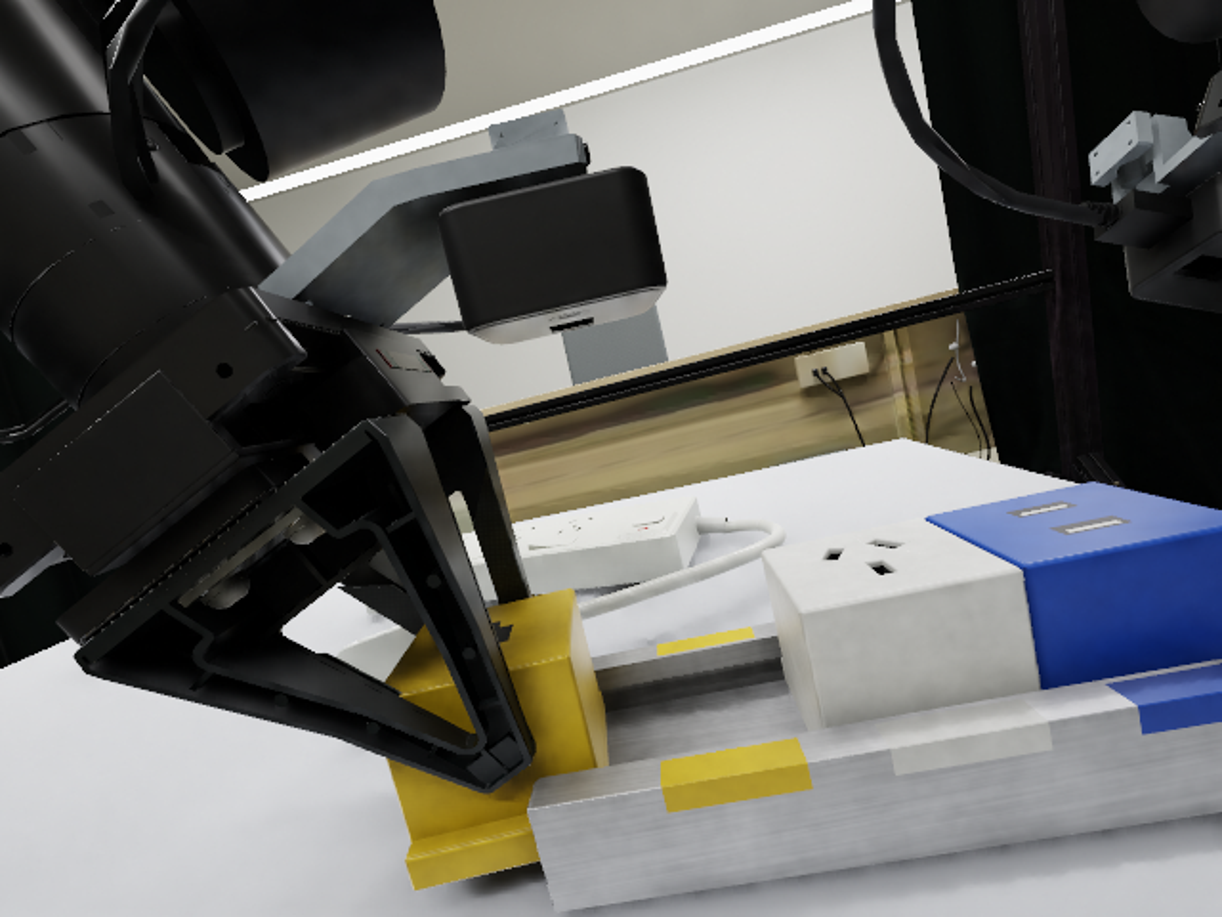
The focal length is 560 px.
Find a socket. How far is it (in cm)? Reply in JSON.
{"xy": [909, 642], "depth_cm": 11.8}
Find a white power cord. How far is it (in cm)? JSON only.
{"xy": [661, 587], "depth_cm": 24.2}
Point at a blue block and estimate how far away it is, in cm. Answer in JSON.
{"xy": [1104, 604], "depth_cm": 11.5}
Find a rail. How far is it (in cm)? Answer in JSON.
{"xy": [695, 801], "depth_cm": 11.6}
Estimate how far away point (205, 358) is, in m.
0.086
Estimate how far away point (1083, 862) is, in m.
0.107
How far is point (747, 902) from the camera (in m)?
0.115
